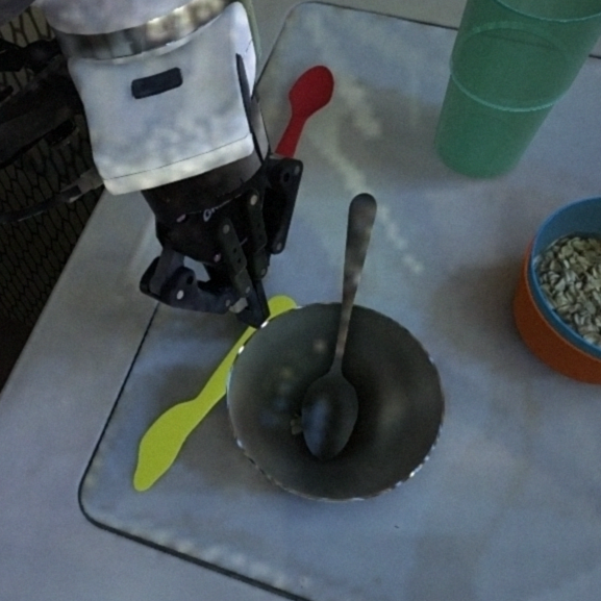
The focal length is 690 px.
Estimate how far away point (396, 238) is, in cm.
50.2
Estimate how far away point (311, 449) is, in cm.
43.6
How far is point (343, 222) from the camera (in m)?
0.511
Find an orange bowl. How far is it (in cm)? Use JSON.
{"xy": [594, 369], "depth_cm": 41.5}
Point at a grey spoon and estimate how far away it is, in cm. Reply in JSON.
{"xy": [328, 419], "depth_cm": 44.1}
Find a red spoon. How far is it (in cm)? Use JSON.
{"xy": [309, 96], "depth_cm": 56.8}
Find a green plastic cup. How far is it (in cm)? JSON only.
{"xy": [485, 96], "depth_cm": 45.0}
